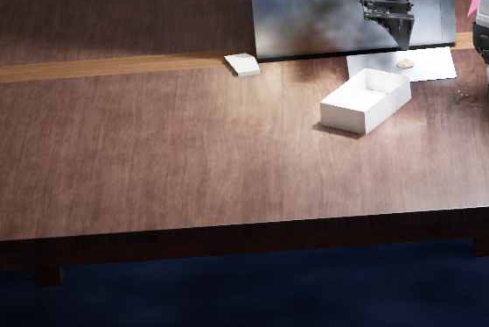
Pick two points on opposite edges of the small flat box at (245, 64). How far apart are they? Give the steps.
Actual size ~ 5.5 cm
Endpoints: (230, 67), (257, 62)
Size in the image = sqrt((257 - 230)**2 + (67 - 62)**2) = 27 px
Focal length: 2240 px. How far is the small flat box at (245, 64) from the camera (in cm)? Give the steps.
Depth = focal length * actual size / size in the image = 2240 * 5.5 / 27 = 456.3 cm
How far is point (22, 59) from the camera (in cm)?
470.6
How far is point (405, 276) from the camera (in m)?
5.212
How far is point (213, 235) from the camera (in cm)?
399.4
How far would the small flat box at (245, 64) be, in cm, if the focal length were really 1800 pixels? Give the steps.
Depth = focal length * actual size / size in the image = 1800 * 5.5 / 27 = 366.7 cm
